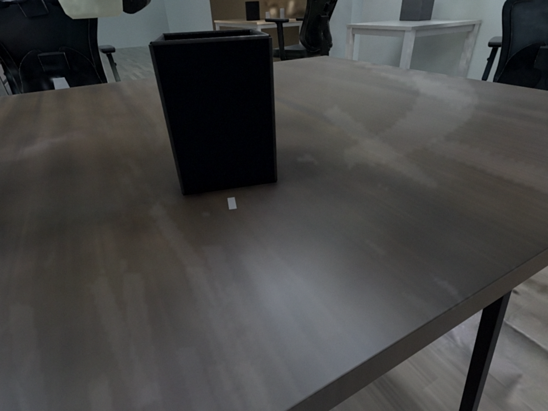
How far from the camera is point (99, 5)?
1.048 feet

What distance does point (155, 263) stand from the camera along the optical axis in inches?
8.12

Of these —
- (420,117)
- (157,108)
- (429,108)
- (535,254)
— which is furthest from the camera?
(157,108)

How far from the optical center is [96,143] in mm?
401

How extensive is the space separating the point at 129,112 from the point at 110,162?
20.6 cm

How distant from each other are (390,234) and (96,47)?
6.412 ft

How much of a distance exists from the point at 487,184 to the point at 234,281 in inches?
9.23

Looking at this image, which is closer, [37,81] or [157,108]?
[157,108]

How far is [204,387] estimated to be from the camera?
138 mm

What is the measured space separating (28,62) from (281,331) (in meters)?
1.99

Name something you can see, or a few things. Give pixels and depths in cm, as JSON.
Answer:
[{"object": "black pen holder", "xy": [205, 129], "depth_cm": 25.3}]

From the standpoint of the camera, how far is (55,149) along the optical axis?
1.273 ft

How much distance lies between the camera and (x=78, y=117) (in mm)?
502

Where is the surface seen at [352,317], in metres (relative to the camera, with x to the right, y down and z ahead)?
(0.041, 0.058, 0.165)

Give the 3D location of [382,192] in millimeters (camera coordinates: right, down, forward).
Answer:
(92, -11, 271)

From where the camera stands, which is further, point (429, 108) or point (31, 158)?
point (429, 108)

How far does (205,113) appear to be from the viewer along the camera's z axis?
247 mm

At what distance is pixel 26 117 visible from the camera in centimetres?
51.6
